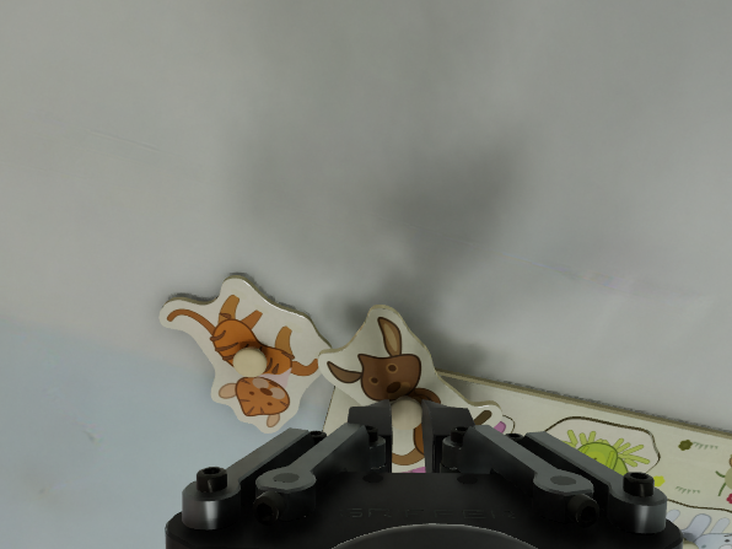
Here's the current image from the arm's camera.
Depth of the wooden puzzle board at (699, 464) from the viewer (millimeters)? about 277 mm
Point (415, 518) is how far from the camera (millimeters)? about 118 mm
What's the distance to point (676, 423) from the camera position (millimeters)? about 272 mm
Which is farther from the spot the photo was taken from, point (276, 430) or point (292, 505)? point (276, 430)
